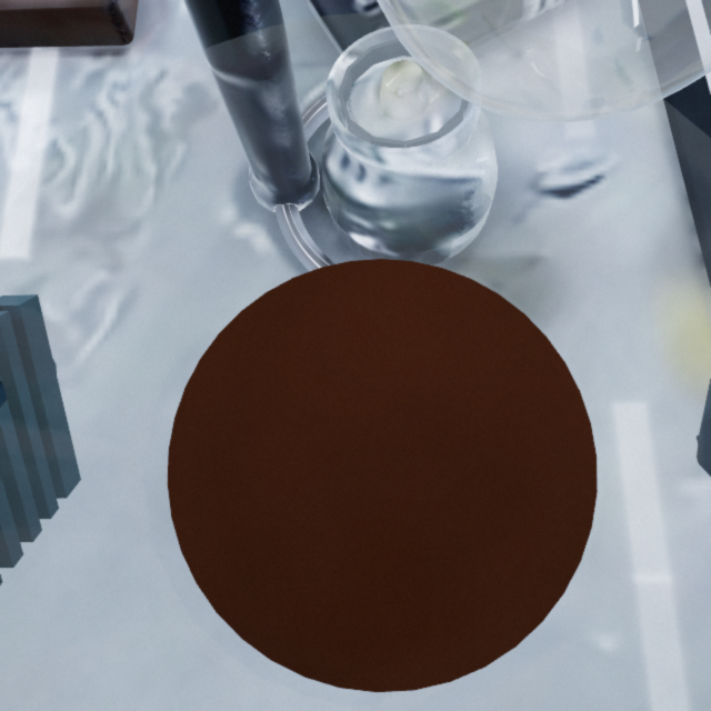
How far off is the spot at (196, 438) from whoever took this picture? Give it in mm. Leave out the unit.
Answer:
100
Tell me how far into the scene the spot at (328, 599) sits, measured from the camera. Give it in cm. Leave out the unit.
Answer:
9.2
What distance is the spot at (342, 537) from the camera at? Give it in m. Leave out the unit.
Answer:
0.095
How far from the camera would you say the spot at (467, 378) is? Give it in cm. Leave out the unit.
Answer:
10.2
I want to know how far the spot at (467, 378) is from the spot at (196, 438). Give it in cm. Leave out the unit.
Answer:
4.5
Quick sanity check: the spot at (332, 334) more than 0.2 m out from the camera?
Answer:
No.
